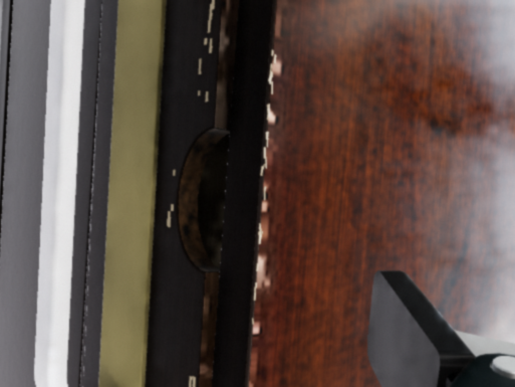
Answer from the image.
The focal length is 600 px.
<question>Would the surface at <86, 193> remain out ahead of the end effector after it moves 19 cm forward? Format: JSON</question>
<answer>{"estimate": false}</answer>
<question>Would the surface at <90, 16> remain out ahead of the end effector after it moves 20 cm forward? Format: JSON</question>
<answer>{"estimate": false}</answer>
<question>Would the surface at <39, 292> remain out ahead of the end effector after it moves 7 cm forward? Format: JSON</question>
<answer>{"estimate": false}</answer>
<question>Q: in the gripper's frame, how should the end effector translate to align with the surface at <90, 16>? Measure in centimeters. Format: JSON Count left and up as positive.</question>
<answer>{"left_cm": 4.3, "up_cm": 6.4}</answer>
<question>How far sideways must you move the gripper to be aligned with the surface at <39, 292>? Measure in centimeters. Format: JSON Positive means left.</question>
<answer>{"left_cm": 5.0}</answer>
<question>The surface at <86, 193>: left or right of the hand? Format: JSON</question>
<answer>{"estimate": "left"}</answer>
